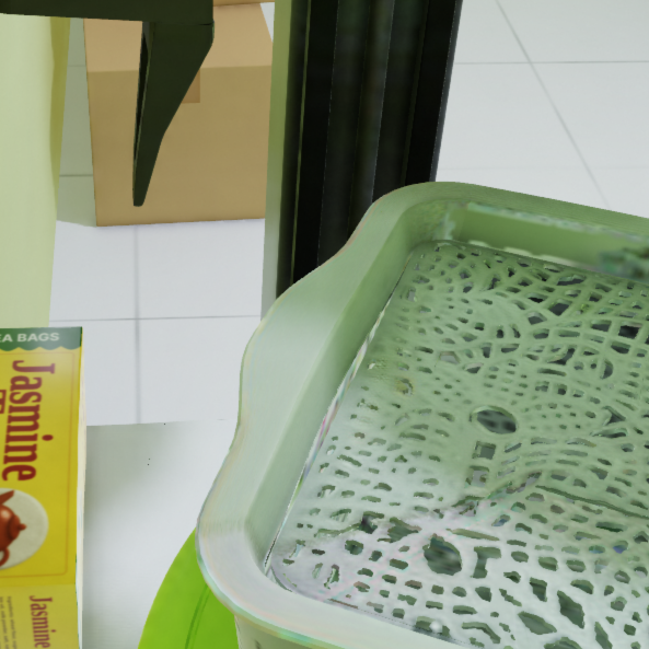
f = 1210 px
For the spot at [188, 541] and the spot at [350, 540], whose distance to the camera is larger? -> spot at [188, 541]
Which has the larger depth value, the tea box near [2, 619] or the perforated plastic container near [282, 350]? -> tea box
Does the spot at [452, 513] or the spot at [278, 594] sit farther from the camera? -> spot at [452, 513]
